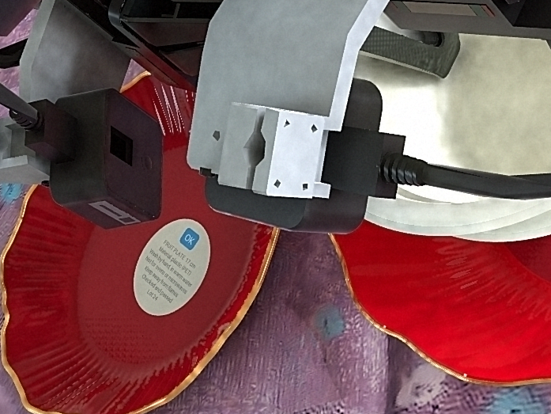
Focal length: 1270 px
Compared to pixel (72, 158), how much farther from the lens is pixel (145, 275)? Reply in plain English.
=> Depth difference is 5.4 inches.
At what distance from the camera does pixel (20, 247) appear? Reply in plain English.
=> Close to 24.8 inches.
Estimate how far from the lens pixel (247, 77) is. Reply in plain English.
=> Maybe 13.1 inches.
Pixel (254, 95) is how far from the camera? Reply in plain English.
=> Close to 13.0 inches.
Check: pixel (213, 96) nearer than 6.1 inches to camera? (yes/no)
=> No.
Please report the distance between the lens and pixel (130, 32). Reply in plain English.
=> I'd estimate 18.0 inches.
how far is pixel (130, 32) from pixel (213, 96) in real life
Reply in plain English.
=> That's roughly 4.9 inches.
